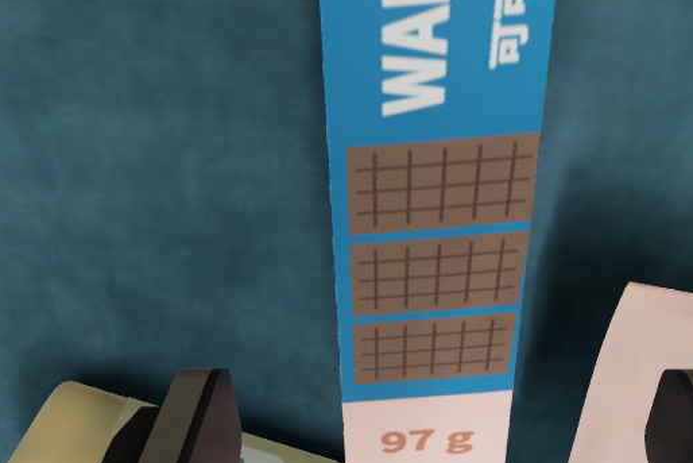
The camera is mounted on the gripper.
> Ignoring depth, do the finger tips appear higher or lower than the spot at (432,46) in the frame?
In the frame, the finger tips appear lower than the spot at (432,46).
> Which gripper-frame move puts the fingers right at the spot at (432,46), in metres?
The TCP reaches the spot at (432,46) after a tool-frame translation of 0.001 m to the left, 0.043 m up and 0.052 m forward.
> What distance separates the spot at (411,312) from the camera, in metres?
The spot at (411,312) sits 0.162 m from the camera.
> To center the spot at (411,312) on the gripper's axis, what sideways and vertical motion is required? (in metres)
Aligning the claw with the spot at (411,312) in gripper coordinates takes 0.005 m to the left and 0.033 m down.
